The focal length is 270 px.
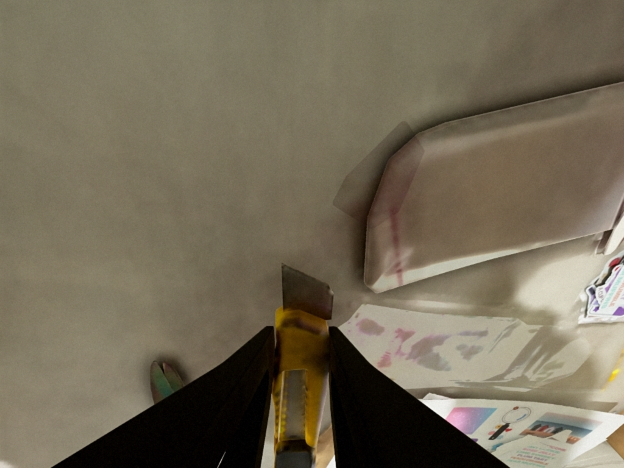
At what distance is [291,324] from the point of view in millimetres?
84

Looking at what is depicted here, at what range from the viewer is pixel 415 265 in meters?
0.133

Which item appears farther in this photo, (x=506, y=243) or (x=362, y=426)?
(x=506, y=243)

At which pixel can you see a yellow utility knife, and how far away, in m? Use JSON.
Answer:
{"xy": [301, 370], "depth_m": 0.098}

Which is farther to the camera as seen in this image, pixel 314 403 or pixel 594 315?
pixel 594 315

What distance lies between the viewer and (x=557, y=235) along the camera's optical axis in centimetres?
13.3

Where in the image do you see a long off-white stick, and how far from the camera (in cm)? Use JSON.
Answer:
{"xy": [611, 244], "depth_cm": 13.9}

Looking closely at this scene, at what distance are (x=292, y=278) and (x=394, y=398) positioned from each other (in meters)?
0.043

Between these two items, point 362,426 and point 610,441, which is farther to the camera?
point 610,441

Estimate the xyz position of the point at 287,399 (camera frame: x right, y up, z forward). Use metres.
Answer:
(-0.010, -0.064, 0.104)

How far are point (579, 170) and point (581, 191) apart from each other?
0.012 metres

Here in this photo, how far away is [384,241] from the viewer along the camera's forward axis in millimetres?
124

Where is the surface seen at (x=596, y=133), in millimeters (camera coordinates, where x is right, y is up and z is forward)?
(117, 41, 110)

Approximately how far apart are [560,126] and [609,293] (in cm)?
12.5

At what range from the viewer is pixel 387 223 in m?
0.120

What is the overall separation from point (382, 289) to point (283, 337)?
0.227 feet

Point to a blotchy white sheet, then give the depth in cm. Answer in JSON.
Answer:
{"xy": [498, 358], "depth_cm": 18.3}

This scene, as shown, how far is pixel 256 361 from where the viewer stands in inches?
2.74

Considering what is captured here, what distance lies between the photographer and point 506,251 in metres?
0.135

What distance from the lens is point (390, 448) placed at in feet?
0.121
